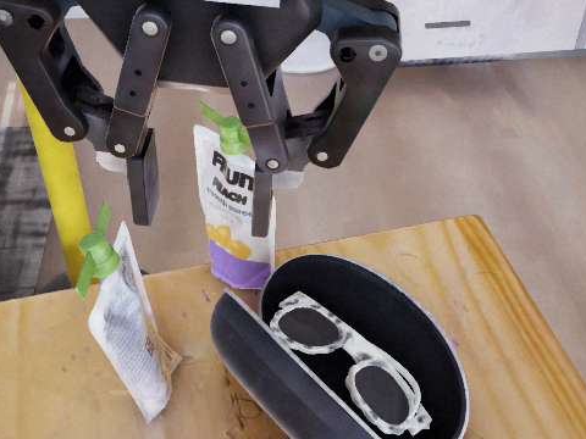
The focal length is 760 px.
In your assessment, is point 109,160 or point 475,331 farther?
point 475,331

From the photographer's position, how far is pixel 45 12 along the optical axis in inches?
9.83

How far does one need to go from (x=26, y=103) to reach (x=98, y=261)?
3.184 ft

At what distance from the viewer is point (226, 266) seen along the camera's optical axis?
54.0cm

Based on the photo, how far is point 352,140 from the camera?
0.275 metres

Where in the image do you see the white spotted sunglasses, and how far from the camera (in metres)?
[308,323], 0.485 metres

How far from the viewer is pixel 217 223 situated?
53.1cm

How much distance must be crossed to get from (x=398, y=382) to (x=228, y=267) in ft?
0.485

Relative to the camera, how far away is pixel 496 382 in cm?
49.2

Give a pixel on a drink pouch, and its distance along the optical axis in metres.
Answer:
(117, 300), 0.421 metres

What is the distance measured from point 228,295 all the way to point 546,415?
0.212 m

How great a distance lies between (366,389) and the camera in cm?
45.1

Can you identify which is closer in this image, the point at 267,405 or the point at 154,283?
the point at 267,405

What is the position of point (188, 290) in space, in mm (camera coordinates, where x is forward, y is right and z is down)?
(548, -75, 51)

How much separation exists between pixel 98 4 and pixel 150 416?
293mm

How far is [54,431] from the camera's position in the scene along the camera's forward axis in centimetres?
46.7

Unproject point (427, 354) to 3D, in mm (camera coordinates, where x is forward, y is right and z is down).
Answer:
(474, 84, 84)

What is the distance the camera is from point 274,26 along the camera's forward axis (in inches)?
9.78

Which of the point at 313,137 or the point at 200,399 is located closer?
the point at 313,137
